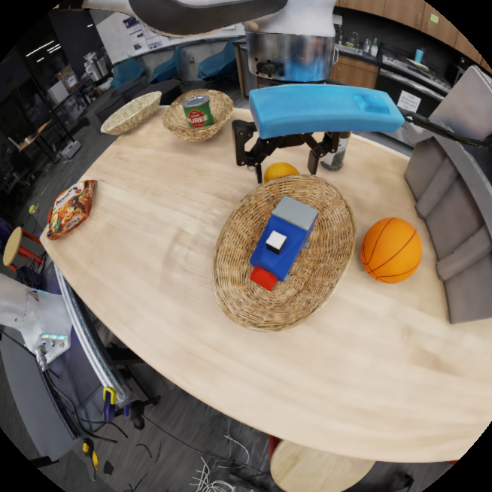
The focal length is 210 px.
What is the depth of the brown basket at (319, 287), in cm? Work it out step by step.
True size ≈ 15.7 cm
Edge pixels: (224, 223), (341, 282)
Apparent size = √((341 − 224)² + (282 − 223)²) = 131 px
Depth = focal length × true size / apparent size = 210 × 15.7 / 131 = 25.2 cm
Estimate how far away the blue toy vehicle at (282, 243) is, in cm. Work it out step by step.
True size ≈ 11.5 cm
Edge pixels: (262, 287), (302, 203)
Apparent size = √((302 − 262)² + (287 − 203)²) = 93 px
Depth = focal length × true size / apparent size = 210 × 11.5 / 93 = 26.0 cm
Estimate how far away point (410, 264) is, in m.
0.192
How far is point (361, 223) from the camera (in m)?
0.301
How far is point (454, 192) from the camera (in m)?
0.191
